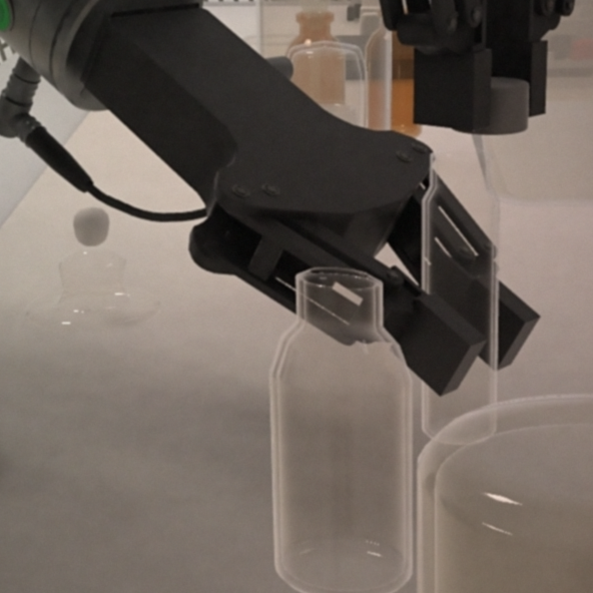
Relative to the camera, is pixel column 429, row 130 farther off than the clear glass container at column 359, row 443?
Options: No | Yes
Yes
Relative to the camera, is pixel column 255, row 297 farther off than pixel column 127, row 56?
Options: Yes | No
Yes
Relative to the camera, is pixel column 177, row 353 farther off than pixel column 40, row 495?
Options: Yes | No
Yes
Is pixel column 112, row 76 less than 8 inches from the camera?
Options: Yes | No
No
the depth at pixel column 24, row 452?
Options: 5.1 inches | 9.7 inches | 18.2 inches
18.2 inches
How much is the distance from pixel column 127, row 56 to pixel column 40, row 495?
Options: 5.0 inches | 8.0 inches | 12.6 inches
5.0 inches
